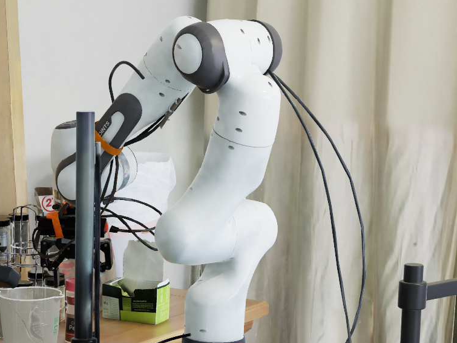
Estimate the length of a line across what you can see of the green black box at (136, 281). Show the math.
Actual size ≈ 13.8 cm
Edge pixels: (109, 281), (169, 282)
Size in the image = √((169 - 109)² + (282 - 281)²) = 60 px
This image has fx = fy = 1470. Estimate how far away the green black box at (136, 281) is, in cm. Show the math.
Depth = focal length × actual size / size in the image = 1470 × 13.8 / 60 = 338.1 cm
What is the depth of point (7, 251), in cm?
310.1
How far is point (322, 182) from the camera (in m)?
3.807
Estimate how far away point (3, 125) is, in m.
3.250
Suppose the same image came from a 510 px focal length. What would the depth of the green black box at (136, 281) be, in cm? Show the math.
Depth = focal length × actual size / size in the image = 510 × 13.8 / 60 = 117.3 cm
